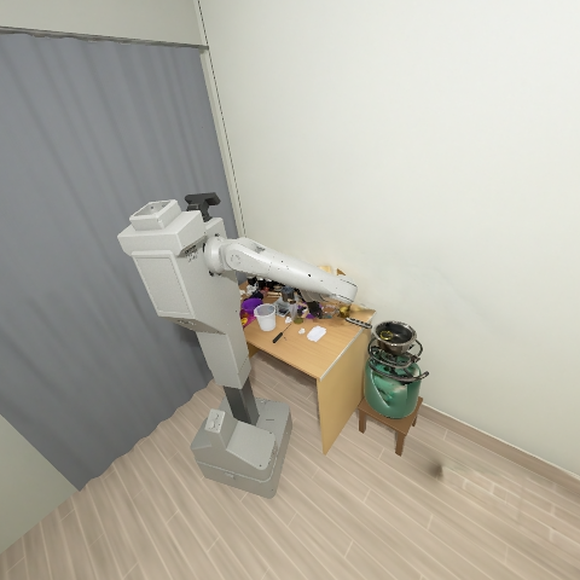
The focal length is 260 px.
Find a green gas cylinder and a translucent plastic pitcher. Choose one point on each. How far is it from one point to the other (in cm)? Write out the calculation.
Green gas cylinder: pixel (384, 394), depth ≈ 146.3 cm
Translucent plastic pitcher: pixel (266, 322), depth ≈ 164.5 cm
Gap in the image plane ≈ 75.9 cm
Depth gap = 164.5 − 146.3 = 18.2 cm
Total distance = √(gap in the image plane² + depth gap²) = √(75.9² + 18.2²) = 78.1 cm
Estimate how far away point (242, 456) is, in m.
1.371
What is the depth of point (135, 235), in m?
0.892
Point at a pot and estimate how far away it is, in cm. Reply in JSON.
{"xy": [393, 347], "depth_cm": 138.1}
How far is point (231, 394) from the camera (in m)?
1.524
